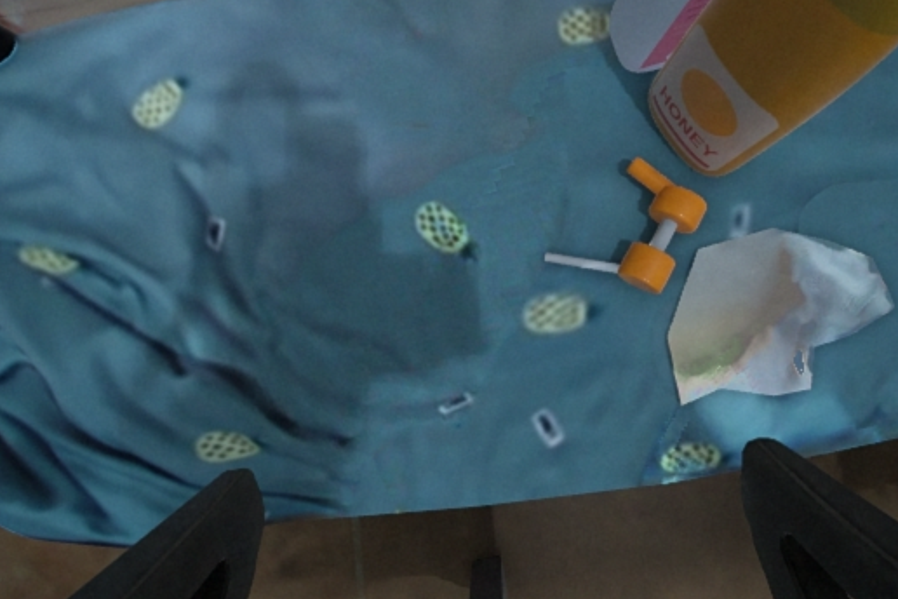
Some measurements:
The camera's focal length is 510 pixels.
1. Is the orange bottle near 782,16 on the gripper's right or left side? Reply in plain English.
The lateral correction needed for the orange bottle near 782,16 is to the right.
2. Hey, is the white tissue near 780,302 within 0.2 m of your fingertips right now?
Nope.
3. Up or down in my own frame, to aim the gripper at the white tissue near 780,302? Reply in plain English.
In the gripper's own frame, the vertical direction toward the white tissue near 780,302 is down.
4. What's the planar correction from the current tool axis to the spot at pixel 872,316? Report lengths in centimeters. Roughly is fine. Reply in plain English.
The in-plane displacement from the gripper axis to the spot at pixel 872,316 amounts to 26 cm to the right and 11 cm down.
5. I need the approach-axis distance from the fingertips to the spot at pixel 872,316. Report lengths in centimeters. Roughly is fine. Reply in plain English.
The forward distance from the fingertips along the approach axis to the spot at pixel 872,316 is 20 cm.
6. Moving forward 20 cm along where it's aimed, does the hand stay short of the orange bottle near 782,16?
Nope.
